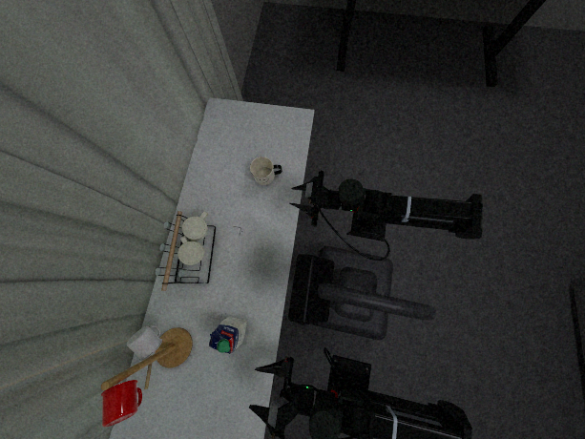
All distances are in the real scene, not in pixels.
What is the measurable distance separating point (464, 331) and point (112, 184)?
2027 mm

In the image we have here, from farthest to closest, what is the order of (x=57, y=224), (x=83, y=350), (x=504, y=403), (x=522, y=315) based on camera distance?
(x=522, y=315)
(x=504, y=403)
(x=83, y=350)
(x=57, y=224)

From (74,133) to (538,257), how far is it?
2527 mm

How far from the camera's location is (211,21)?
3.459ft

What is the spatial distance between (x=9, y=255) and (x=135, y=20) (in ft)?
2.185

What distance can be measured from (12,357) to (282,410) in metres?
0.569

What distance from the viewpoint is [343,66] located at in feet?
6.550

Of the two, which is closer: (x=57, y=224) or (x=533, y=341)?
(x=57, y=224)

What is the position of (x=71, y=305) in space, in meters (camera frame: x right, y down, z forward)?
(-0.559, 0.218, 0.581)

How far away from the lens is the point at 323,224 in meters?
1.691

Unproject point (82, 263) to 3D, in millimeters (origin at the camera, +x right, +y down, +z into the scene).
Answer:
(-546, 115, 597)

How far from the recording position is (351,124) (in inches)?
74.48

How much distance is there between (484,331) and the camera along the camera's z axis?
4.885ft

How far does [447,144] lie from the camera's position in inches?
71.82

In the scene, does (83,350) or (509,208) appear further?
(509,208)

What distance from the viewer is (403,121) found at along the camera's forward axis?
1.886 m

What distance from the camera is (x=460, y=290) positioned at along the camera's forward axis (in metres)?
1.554

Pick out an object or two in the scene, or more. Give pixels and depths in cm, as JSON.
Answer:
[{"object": "wooden mug tree", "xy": [177, 350], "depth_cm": 82.8}, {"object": "white mug", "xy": [141, 344], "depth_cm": 68.5}, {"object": "red mug", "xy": [115, 404], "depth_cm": 53.2}, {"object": "black wire cup rack", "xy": [166, 226], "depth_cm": 78.0}, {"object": "cream mug", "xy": [196, 233], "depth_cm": 79.2}, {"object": "cream cup", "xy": [261, 169], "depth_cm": 100.0}]
